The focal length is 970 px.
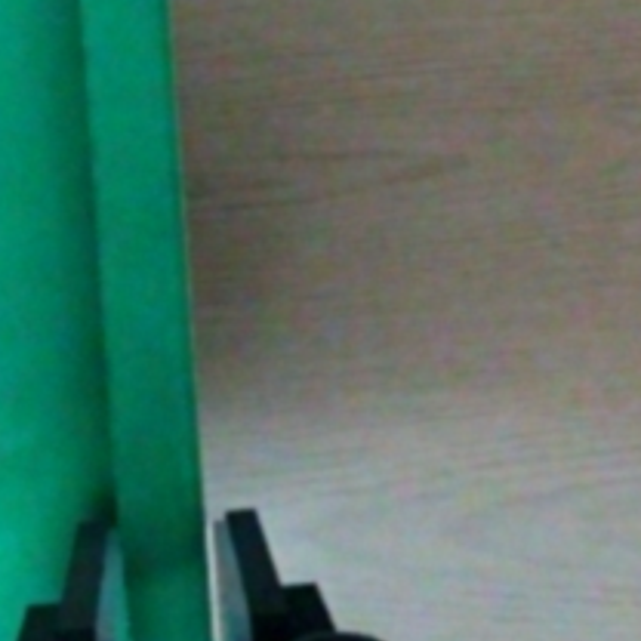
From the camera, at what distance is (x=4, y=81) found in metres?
0.139

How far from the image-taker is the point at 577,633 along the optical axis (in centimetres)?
58.1

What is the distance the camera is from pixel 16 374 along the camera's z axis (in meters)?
0.145

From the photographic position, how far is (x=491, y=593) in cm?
57.6

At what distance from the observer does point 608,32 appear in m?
0.535

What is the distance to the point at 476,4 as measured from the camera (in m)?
0.531

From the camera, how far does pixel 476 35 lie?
0.533m
